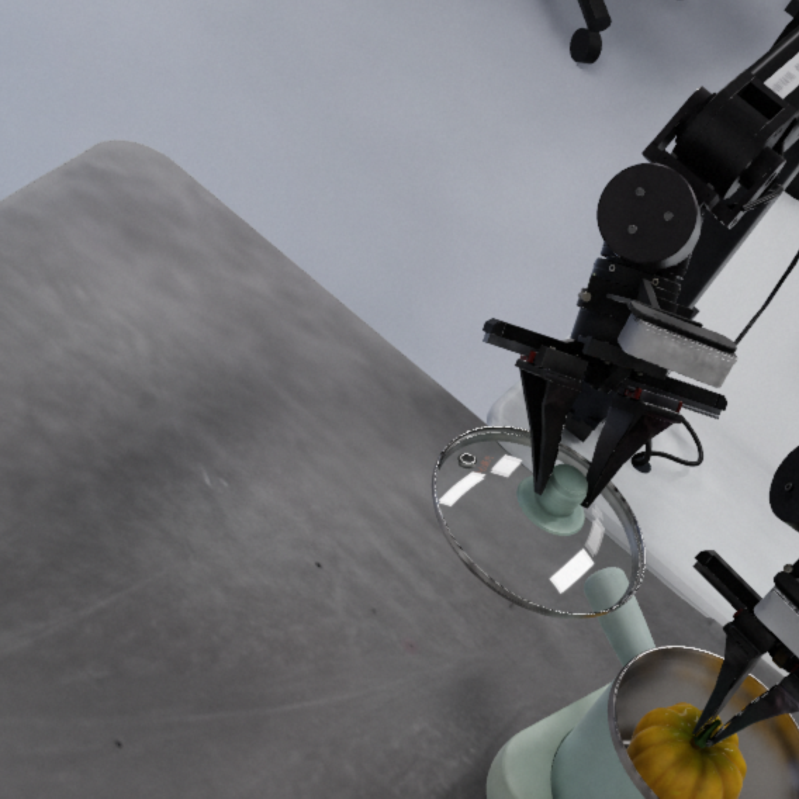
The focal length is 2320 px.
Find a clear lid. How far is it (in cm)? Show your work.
Location: (518, 539)
Edge pixels: (450, 441), (624, 604)
Span in the image = √((624 - 450)² + (604 - 441)²) = 238 px
Physical span ≈ 15.6 cm
Distance from the camera = focal length × physical span / span in the image = 2320 × 15.6 / 238 = 152.1 cm
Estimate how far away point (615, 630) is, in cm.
162.4
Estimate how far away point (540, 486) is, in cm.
148.8
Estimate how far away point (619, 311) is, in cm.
146.8
